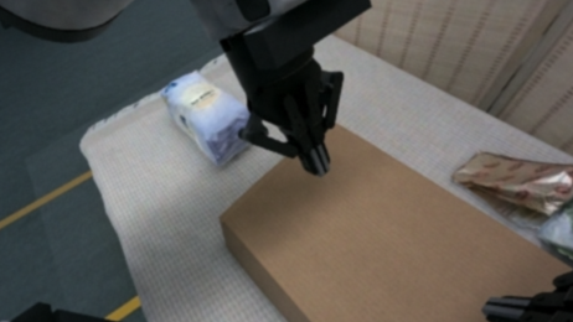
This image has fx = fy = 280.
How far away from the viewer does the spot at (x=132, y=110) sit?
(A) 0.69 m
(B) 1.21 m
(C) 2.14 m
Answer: (A) 0.69 m
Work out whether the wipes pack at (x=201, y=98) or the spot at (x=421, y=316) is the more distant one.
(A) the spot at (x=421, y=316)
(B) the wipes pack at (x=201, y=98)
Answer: (B) the wipes pack at (x=201, y=98)
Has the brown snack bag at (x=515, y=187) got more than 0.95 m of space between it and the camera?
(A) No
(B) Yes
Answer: (A) No
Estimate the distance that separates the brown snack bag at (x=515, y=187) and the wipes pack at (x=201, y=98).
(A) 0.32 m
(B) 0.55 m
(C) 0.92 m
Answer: (B) 0.55 m
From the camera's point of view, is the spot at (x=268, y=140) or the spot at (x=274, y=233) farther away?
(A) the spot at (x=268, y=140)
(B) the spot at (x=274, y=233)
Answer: (B) the spot at (x=274, y=233)
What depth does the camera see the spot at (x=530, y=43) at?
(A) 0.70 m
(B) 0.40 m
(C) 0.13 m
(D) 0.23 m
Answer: (A) 0.70 m
